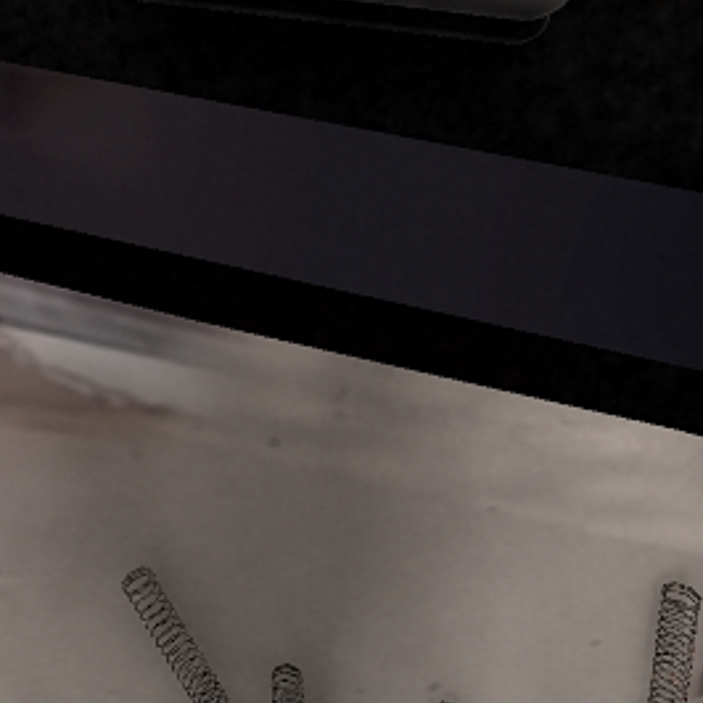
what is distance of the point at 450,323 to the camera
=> 89.1 cm.
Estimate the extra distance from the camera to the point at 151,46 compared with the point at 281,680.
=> 57.1 cm.
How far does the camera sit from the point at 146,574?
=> 12.6 cm.
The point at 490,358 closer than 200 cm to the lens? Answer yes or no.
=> Yes.
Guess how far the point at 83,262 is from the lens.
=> 78.0 cm.
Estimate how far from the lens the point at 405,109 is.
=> 78.7 cm.
